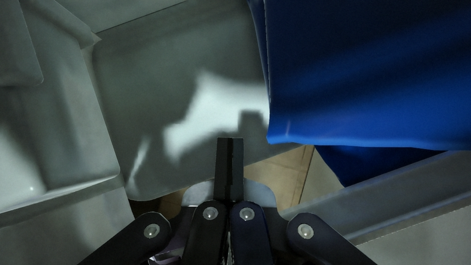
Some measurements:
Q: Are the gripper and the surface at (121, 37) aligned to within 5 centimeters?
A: No
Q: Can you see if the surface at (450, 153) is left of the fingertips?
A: No
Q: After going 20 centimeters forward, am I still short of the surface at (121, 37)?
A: No
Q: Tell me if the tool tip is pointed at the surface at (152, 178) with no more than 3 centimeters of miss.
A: No
